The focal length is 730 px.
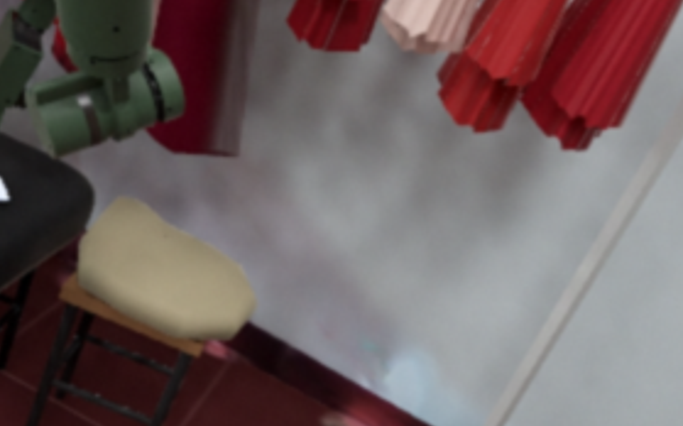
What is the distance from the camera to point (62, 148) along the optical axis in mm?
670

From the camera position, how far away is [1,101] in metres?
0.958

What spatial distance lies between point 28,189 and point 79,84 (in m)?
0.590

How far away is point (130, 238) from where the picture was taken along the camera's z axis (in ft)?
3.909

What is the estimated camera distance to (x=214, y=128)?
4.524 feet

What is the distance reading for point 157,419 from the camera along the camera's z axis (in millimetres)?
1248

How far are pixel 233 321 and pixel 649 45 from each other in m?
0.728

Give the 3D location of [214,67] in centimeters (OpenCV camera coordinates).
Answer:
(-23.1, -26.4, 132.3)

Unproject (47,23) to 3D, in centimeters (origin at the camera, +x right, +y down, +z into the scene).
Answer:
(-37.6, -24.3, 93.6)

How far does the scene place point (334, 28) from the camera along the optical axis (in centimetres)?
107.0

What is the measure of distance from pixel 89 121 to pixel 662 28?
723 millimetres

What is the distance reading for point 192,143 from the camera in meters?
1.349

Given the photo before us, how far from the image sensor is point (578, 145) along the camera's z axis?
40.39 inches

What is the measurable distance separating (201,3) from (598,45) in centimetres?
65.7
